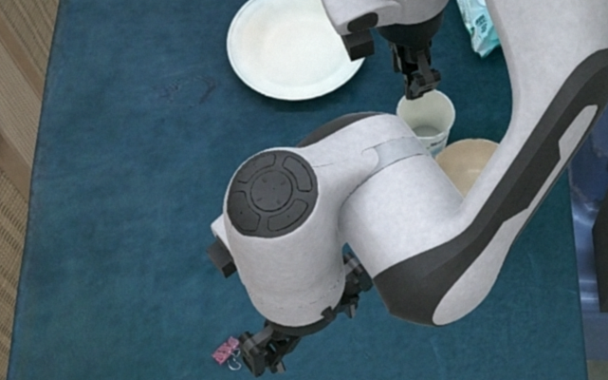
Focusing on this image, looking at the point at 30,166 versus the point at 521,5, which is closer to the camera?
the point at 521,5

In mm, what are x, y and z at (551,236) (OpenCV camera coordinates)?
(307, 57, 1223)

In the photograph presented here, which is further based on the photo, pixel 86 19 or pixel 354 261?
pixel 86 19

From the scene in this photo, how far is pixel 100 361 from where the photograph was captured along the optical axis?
120.9 cm

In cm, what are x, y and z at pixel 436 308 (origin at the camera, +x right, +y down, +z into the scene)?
(9.8, 8.8, 73.2)

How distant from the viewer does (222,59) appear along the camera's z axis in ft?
4.557

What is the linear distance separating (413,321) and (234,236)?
15.2 cm

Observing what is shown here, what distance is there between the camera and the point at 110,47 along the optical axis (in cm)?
141.7

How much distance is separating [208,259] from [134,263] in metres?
0.095

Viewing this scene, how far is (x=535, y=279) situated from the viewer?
1200 mm

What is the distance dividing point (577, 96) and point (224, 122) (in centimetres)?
75.0

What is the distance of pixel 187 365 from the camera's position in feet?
3.924

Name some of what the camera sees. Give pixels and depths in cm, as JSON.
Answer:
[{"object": "pink binder clip", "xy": [232, 345], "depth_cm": 119.1}]

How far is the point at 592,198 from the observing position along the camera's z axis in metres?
1.601

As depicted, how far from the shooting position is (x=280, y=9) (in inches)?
55.30

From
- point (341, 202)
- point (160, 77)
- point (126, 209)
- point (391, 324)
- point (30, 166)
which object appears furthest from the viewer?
point (30, 166)

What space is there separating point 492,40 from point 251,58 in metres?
0.330

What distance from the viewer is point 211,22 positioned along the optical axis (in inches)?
55.88
